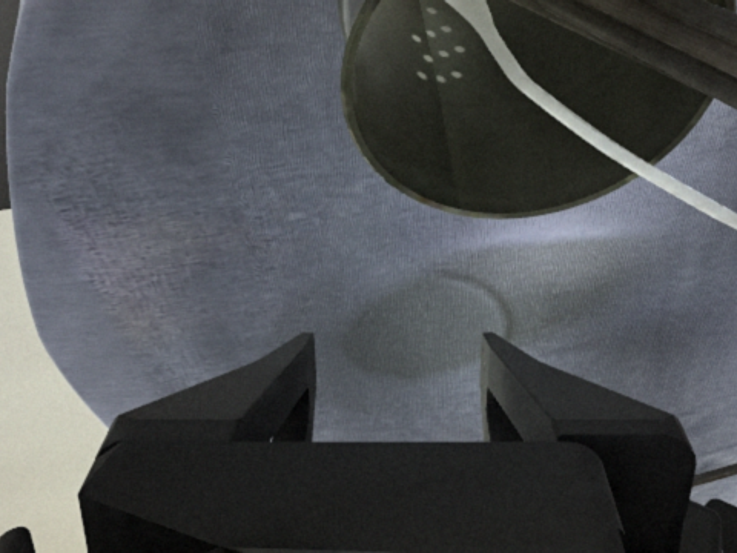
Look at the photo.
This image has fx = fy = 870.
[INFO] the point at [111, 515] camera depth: 114 millimeters.
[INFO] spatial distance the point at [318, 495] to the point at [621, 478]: 44 millimeters.
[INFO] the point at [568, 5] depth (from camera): 207 millimeters.
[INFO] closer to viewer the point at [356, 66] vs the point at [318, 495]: The point at [318, 495].
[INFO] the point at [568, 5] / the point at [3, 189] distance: 731 millimeters.
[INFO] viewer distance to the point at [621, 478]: 123 millimeters.
